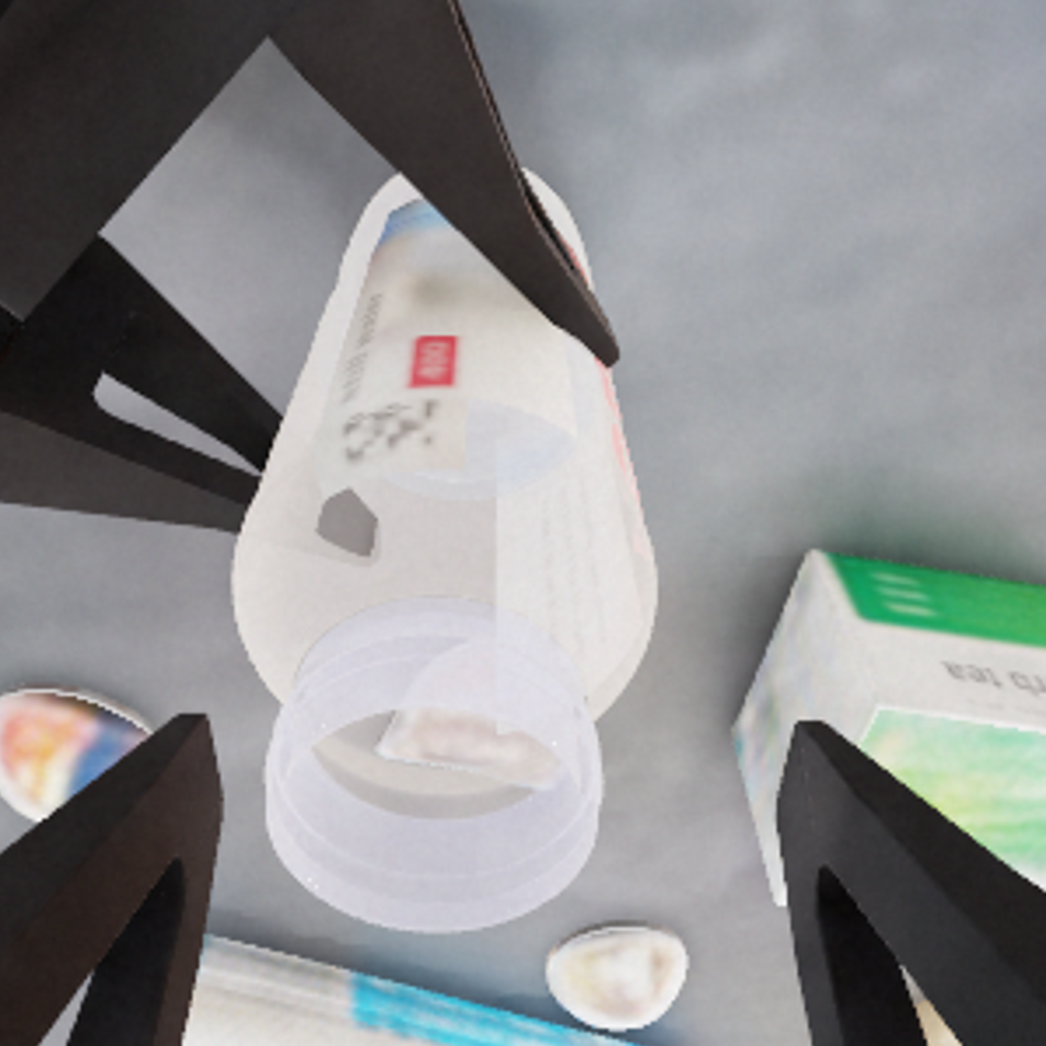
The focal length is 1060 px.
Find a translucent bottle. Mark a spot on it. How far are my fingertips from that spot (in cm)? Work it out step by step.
Where the fingertips would meet: at (500, 762), depth ≈ 11.4 cm
Translucent bottle: at (449, 491), depth ≈ 12.4 cm
Ahead = object depth - fingertip depth = 12.4 - 11.4 = 1.0 cm
Right of the fingertips ≈ -0.6 cm
Down from the fingertips ≈ -3.0 cm
Straight-line distance = sqrt(ahead^2 + right^2 + down^2) = sqrt(1.0^2 + (-0.6)^2 + (-3.0)^2) = 3.2 cm
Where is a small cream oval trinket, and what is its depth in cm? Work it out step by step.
Location: (596, 988)
Opposite edges: (545, 974), (684, 974)
Size in the image = 684 - 545 = 139 px
Physical size ≈ 5.6 cm
Distance from the camera = focal length * physical size / size in the image = 1060 * 5.6 / 139 = 42.7 cm
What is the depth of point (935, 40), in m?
0.24
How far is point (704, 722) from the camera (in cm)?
35.7
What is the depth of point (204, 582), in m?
0.33
